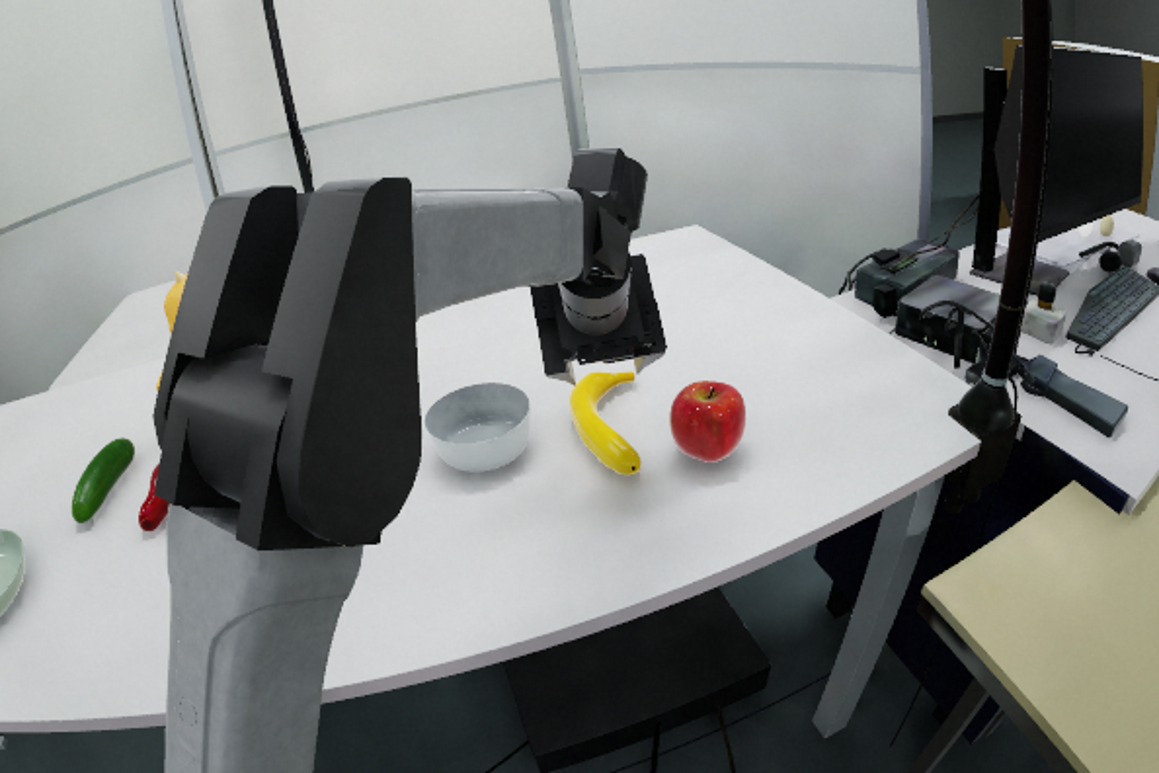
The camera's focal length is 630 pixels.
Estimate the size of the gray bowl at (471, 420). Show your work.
Real span ≈ 10.8 cm
Edge pixels: (431, 439), (530, 415)
Apparent span = √((530 - 431)² + (439 - 415)²) = 102 px
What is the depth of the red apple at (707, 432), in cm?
63.0
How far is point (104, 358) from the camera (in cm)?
114.4
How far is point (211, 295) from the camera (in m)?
0.215
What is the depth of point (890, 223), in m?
1.358
